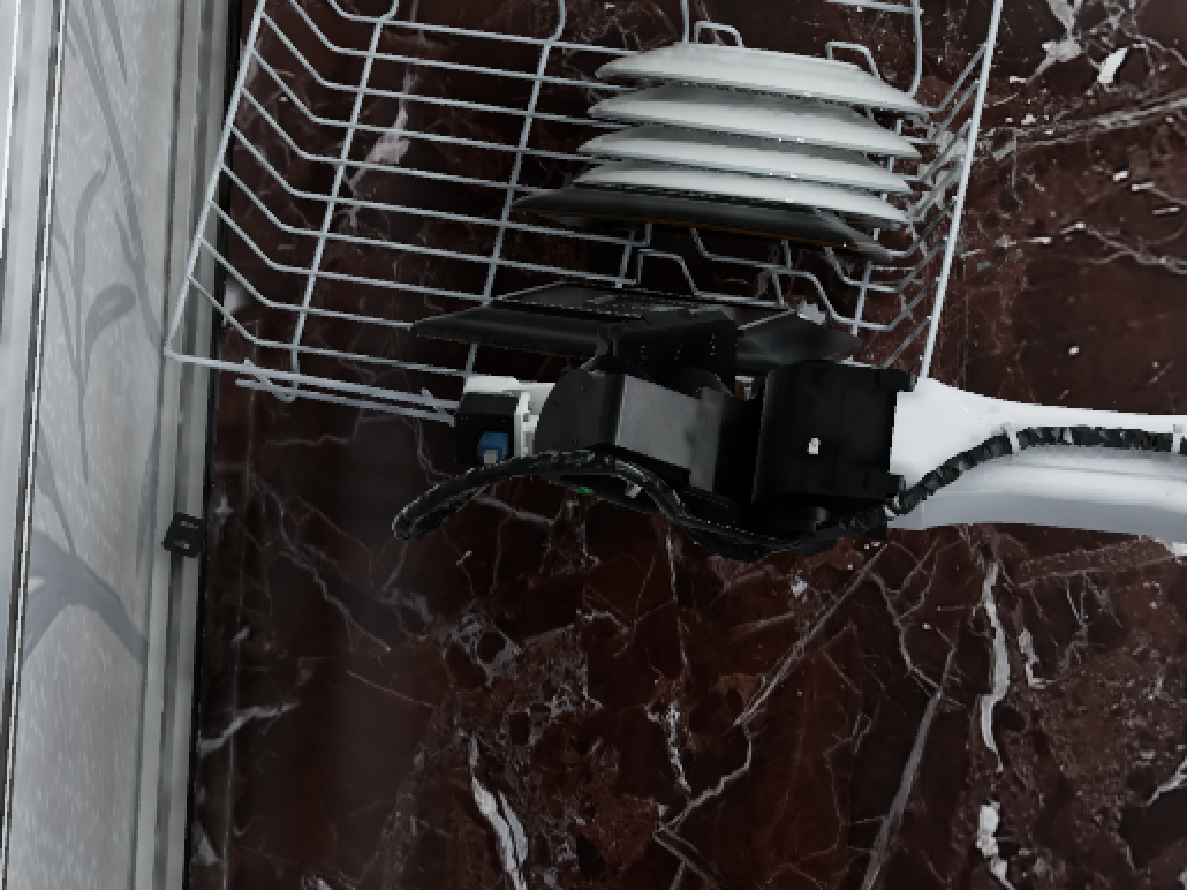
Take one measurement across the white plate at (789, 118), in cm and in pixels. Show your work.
True size ≈ 16.8 cm
Opposite edges: (614, 96), (898, 135)
Size in the image = √((898 - 614)² + (135 - 96)²) = 287 px
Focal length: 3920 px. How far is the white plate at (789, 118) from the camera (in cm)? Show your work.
Distance = focal length · true size / size in the image = 3920 · 16.8 / 287 = 229.5 cm
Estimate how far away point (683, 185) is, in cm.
222.5
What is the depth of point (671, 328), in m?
1.995
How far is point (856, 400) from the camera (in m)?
1.859
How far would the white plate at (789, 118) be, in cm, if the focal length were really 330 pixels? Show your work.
Distance = focal length · true size / size in the image = 330 · 16.8 / 287 = 19.3 cm
